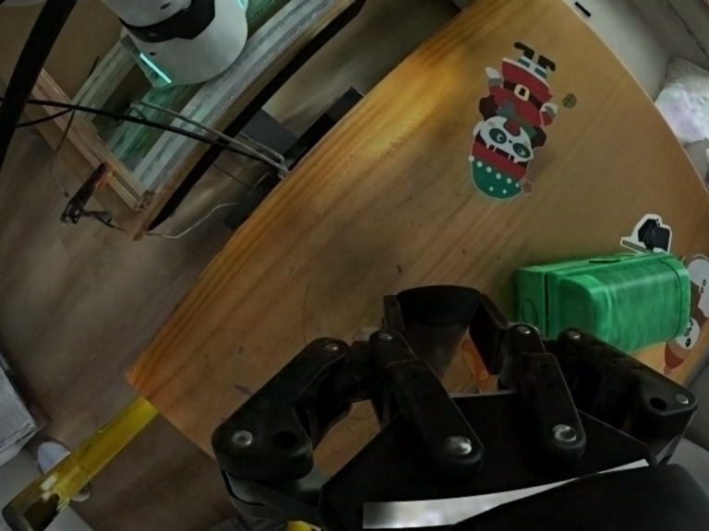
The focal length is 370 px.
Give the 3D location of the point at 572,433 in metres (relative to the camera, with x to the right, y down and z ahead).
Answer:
(0.048, 0.037, 0.065)

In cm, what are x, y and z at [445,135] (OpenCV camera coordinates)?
(7.7, -11.0, 29.2)

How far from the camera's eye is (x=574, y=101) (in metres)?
0.292

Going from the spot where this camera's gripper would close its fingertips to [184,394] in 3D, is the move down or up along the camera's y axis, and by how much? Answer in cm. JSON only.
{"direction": "down", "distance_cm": 9.8}

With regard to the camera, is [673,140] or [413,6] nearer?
[673,140]

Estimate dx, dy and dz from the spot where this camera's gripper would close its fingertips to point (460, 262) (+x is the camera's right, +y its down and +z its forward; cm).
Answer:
(5.1, -2.4, 13.2)

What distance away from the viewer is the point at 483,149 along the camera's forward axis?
29.4 centimetres

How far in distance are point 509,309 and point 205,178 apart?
1182 millimetres

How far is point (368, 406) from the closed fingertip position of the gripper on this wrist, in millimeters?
175

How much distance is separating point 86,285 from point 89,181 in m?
1.086

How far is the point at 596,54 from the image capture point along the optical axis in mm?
288

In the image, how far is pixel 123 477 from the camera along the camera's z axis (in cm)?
129.3

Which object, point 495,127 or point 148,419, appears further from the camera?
point 148,419

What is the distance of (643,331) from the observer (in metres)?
0.207

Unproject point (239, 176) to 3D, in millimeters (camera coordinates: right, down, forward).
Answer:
(-401, -311, 1219)

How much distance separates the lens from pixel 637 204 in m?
0.301

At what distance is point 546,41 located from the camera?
0.286m

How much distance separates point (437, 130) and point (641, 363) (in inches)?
9.80

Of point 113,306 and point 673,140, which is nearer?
point 673,140

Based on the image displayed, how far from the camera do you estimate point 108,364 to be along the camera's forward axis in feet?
4.112

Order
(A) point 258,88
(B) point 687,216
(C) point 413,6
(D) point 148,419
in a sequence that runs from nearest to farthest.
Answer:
(B) point 687,216, (A) point 258,88, (D) point 148,419, (C) point 413,6

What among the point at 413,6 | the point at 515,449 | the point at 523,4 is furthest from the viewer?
the point at 413,6

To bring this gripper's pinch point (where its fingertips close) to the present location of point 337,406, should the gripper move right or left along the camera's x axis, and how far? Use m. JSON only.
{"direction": "left", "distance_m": 0.043}

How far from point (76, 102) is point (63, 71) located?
0.137 metres

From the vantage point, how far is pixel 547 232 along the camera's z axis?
301 millimetres

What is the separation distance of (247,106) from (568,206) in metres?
0.473

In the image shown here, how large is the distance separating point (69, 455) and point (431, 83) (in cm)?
81.1
